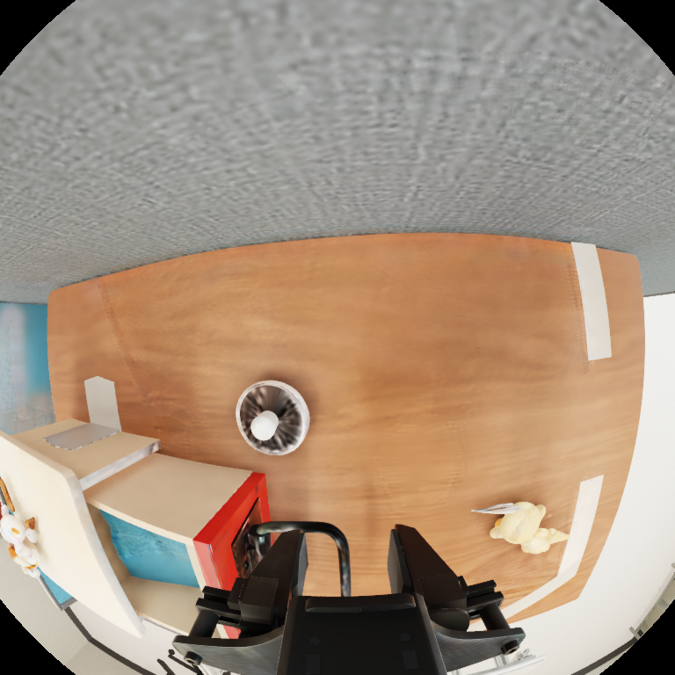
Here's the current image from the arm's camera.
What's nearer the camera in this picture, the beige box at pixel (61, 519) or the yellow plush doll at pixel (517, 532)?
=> the beige box
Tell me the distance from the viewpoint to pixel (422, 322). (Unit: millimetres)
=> 180 millimetres
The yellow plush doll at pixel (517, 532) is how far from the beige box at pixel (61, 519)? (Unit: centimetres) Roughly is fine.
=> 30 centimetres
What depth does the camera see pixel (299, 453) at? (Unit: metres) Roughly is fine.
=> 0.19 metres
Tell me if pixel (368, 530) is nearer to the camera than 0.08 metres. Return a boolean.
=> false
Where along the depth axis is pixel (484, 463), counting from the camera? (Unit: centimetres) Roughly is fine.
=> 18 centimetres
